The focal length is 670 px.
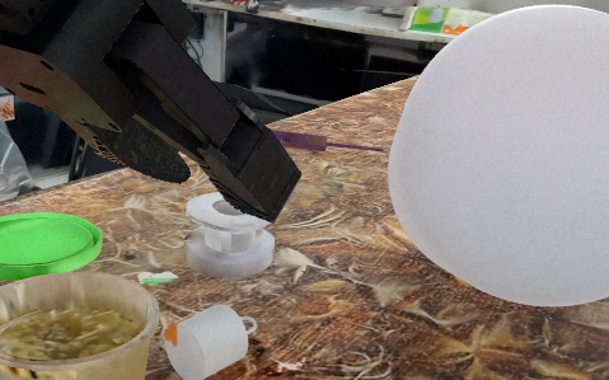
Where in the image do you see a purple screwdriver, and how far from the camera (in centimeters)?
(290, 136), 59.7 centimeters

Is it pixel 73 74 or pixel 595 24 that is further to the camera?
pixel 595 24

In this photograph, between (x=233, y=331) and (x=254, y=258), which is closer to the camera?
(x=233, y=331)

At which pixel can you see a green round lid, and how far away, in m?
(36, 244), 0.377 m

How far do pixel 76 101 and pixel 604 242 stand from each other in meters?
0.207

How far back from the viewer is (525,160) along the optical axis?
0.262 m

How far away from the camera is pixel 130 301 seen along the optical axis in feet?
0.936

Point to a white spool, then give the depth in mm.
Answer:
(235, 237), 371 mm

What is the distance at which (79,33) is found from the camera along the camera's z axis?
0.233 meters

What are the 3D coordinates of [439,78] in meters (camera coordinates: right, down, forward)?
(0.054, -0.045, 0.275)

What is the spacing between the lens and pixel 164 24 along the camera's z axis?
259 mm

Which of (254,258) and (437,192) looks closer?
(437,192)

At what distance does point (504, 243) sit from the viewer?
10.35 inches

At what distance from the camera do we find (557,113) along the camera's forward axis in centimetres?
26.1

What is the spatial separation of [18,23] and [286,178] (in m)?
0.132

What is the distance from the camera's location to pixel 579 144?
0.260m

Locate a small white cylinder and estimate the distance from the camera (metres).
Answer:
[220,343], 0.272 metres

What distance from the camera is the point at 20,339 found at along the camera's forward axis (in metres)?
0.265

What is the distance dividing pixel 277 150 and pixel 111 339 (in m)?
0.107

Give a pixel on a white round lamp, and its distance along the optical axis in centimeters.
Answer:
[596, 186], 25.9 centimeters

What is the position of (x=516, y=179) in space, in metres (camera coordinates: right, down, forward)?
(0.082, -0.004, 0.262)

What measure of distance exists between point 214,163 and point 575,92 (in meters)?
0.145
